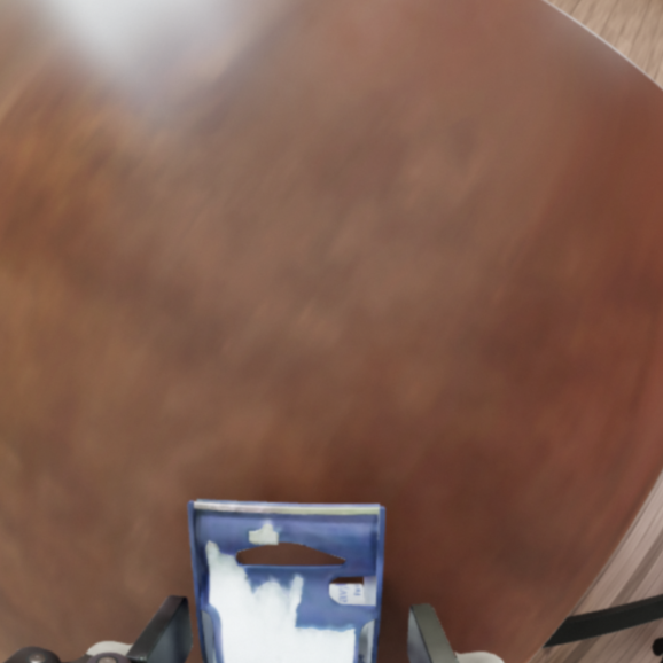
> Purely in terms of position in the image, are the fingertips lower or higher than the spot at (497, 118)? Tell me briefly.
In the image, the fingertips appear lower than the spot at (497, 118).
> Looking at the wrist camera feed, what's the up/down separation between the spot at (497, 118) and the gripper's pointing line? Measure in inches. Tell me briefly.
Just 7.6 in up.
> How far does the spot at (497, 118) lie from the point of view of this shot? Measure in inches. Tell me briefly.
It's roughly 6.3 in from the lens.
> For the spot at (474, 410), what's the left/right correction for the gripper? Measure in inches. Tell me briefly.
Probably 2.6 in to the right.
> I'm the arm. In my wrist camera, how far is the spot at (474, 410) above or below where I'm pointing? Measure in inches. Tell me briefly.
About 2.7 in up.
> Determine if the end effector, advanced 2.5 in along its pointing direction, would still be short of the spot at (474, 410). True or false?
false
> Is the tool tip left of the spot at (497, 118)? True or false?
true
